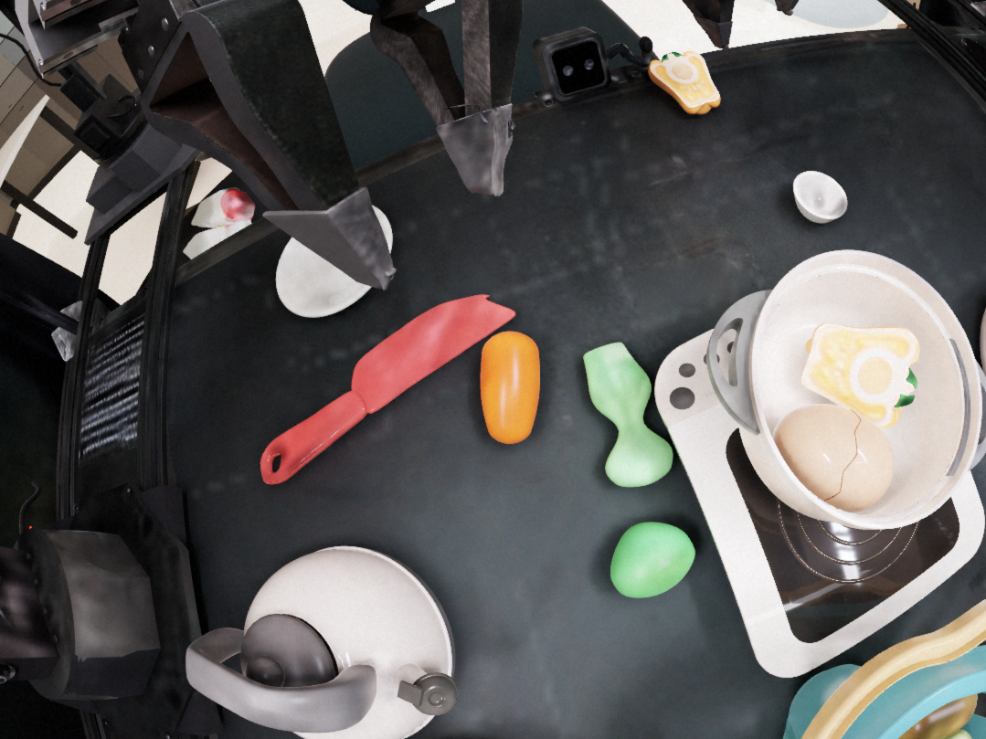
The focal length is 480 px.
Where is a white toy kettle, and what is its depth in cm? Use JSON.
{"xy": [325, 591], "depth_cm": 20.8}
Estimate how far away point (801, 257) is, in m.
0.254
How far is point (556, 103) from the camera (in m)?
0.349
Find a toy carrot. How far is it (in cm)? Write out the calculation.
Location: (518, 379)
Endpoints: (510, 331), (510, 443)
Span in pixels = 443 - 331 = 112 px
True span ≈ 5.9 cm
Depth = focal length × true span / span in pixels = 480 × 5.9 / 112 = 25.3 cm
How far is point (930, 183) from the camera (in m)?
0.237
